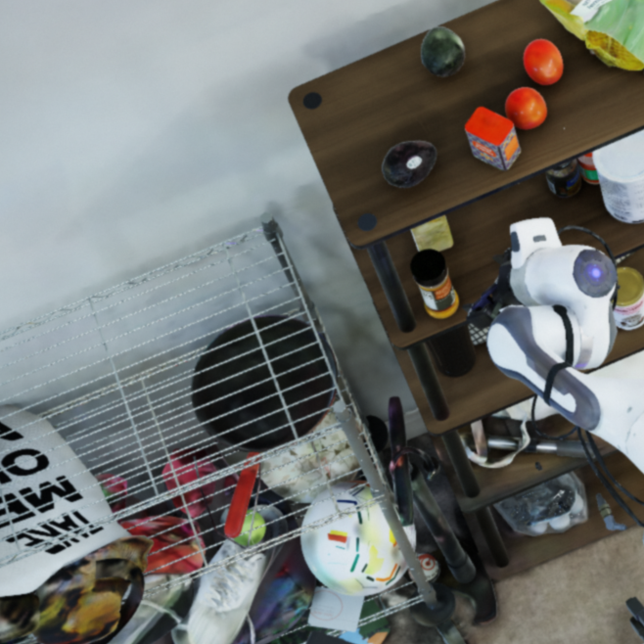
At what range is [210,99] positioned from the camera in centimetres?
451.9

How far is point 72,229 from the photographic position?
4.689m

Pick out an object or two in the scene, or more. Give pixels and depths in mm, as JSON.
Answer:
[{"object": "red handle", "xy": [241, 490], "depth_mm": 4854}]

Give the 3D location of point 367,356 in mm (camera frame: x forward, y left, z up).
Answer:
(5357, -84, -64)

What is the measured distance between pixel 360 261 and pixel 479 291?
0.201 m

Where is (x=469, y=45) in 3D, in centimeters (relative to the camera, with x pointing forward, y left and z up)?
(433.5, -22.0, 41.3)

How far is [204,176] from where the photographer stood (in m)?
4.690

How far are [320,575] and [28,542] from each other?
0.573m

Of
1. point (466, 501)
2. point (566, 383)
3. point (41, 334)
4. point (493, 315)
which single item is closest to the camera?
point (566, 383)

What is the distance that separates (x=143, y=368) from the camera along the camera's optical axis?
5.123m

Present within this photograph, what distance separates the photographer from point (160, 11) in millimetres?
4292

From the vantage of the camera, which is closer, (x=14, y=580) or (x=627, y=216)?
(x=627, y=216)

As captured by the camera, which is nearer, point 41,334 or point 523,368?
point 523,368

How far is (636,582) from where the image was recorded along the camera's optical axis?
213.49 inches

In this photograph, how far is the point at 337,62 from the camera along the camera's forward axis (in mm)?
4551

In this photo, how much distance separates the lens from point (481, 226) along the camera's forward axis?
4.598m

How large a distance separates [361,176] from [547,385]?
463 millimetres

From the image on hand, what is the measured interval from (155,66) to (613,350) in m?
0.967
